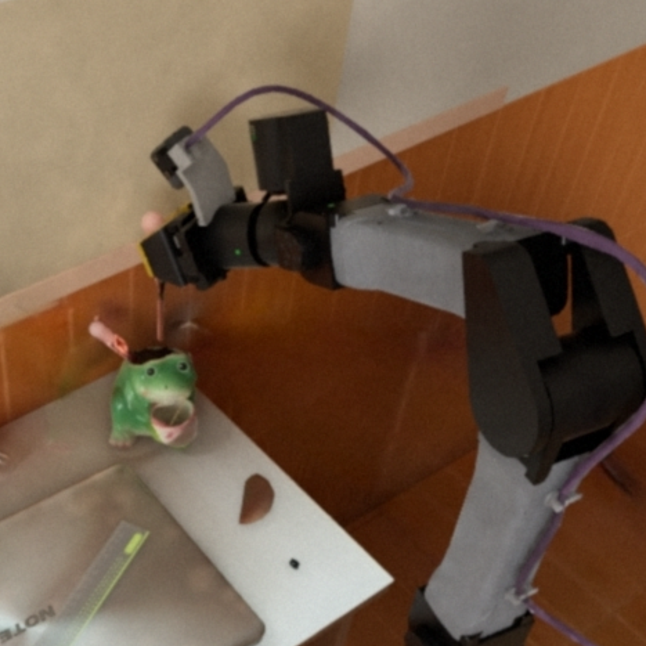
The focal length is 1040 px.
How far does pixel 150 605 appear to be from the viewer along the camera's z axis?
2.987 feet

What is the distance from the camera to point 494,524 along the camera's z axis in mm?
711

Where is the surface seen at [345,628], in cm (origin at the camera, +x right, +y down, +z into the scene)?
(2.4, 31.3, 105.1)

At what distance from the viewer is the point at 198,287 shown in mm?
939

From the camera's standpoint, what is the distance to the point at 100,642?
874mm

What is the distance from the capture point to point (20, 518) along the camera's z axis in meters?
0.961

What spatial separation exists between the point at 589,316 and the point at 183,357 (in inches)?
19.05

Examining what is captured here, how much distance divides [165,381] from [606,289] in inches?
19.88

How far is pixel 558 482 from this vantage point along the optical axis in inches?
26.63

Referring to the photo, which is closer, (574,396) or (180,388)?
(574,396)

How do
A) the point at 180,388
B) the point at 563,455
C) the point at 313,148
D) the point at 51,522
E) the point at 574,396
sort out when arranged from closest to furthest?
the point at 574,396
the point at 563,455
the point at 313,148
the point at 51,522
the point at 180,388

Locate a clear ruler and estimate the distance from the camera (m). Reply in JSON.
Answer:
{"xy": [85, 601], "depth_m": 0.901}

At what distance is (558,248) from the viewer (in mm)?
672

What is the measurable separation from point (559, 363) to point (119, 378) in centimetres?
56.7

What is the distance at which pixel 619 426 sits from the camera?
65.9cm

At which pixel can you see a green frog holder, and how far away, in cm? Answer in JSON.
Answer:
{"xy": [144, 404], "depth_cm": 105.9}

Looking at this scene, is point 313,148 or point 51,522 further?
point 51,522

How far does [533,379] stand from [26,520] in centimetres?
55.2

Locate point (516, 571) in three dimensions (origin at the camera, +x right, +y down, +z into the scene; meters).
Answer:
(0.134, 0.174, 0.734)
